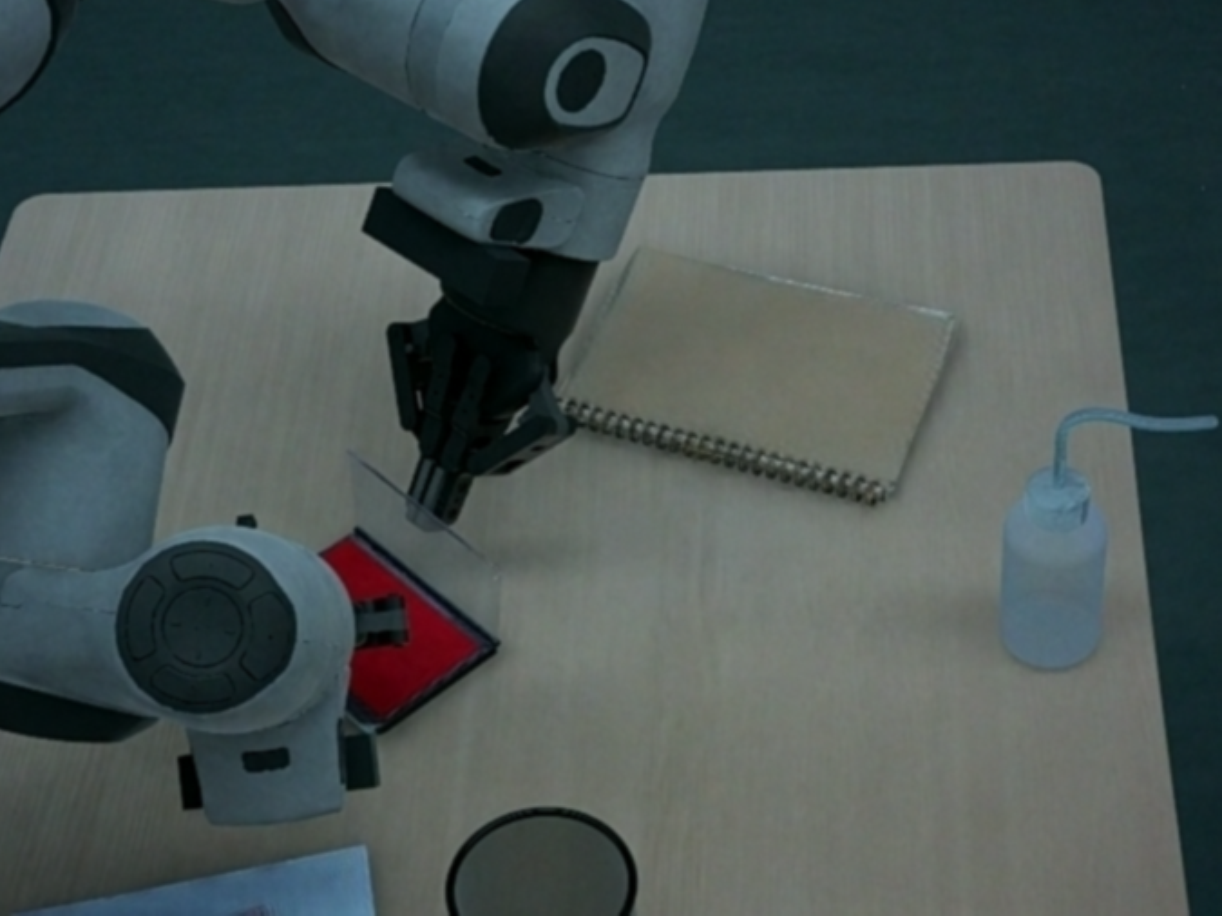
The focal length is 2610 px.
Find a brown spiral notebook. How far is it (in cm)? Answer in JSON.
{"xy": [833, 406], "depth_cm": 149.7}
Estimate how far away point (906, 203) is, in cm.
163.9
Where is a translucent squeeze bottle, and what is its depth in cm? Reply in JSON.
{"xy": [1063, 607], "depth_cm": 131.3}
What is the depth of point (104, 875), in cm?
131.0
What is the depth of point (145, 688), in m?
1.035
